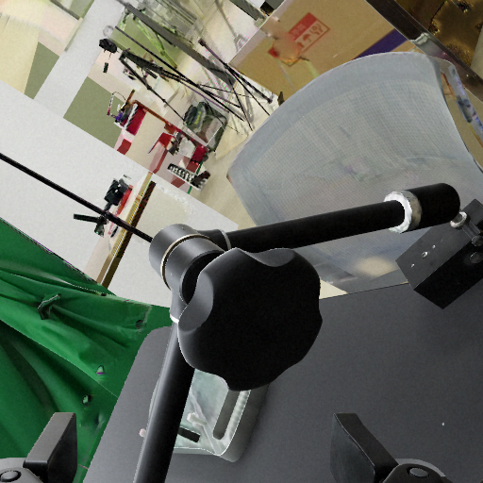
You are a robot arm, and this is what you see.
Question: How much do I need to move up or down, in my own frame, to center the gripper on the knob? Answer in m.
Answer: 0.031 m up relative to the gripper axis.

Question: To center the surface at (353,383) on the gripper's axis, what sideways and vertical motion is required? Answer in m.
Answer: It's 0.150 m right and 0.081 m down.

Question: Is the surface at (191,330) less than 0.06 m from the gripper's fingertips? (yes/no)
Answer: Yes

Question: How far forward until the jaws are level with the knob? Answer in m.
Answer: Looks like 0.039 m.

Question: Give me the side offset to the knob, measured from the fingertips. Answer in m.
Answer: It comes to 0.017 m right.

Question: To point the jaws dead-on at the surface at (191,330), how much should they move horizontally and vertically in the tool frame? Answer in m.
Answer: It's 0.004 m left and 0.026 m up.

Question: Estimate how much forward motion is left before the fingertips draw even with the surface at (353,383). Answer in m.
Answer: 0.264 m.

